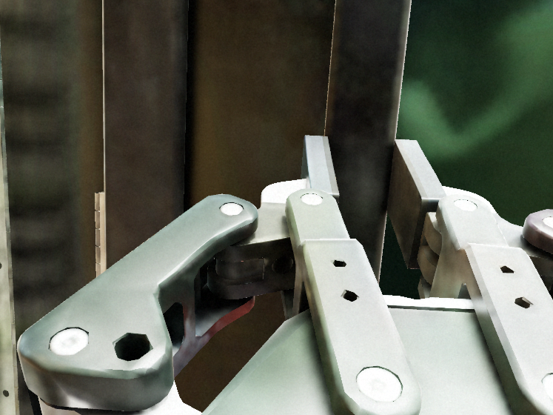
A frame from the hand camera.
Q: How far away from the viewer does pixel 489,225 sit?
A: 120 mm.
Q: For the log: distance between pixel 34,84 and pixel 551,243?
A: 221 mm.
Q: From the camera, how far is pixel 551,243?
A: 119 mm.
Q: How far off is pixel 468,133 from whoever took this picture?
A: 392 mm.
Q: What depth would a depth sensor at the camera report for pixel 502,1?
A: 370 mm.
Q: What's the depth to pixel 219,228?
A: 113 mm.
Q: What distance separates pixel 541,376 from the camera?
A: 78 mm.
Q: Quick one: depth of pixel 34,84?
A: 244 mm.
